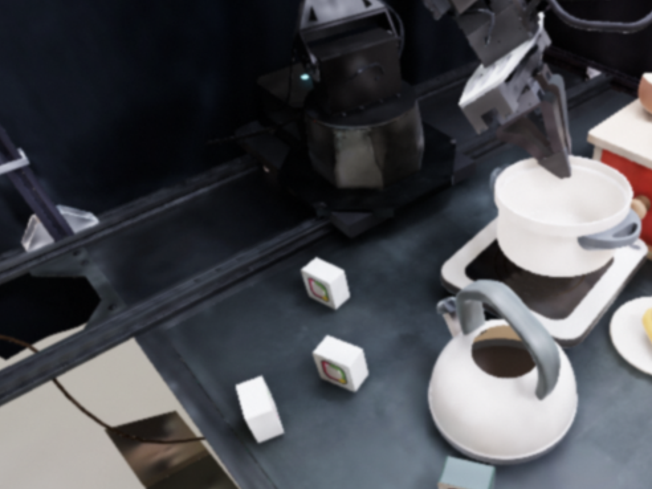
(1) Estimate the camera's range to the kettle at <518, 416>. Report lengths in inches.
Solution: 14.4
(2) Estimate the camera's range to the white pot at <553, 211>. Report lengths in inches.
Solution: 19.9
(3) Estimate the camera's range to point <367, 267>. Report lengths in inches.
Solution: 23.5
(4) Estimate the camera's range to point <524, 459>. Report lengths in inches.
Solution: 15.0
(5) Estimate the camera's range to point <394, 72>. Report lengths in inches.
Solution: 24.8
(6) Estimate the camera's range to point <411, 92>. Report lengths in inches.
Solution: 25.3
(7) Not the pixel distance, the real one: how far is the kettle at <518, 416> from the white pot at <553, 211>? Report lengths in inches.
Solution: 8.8
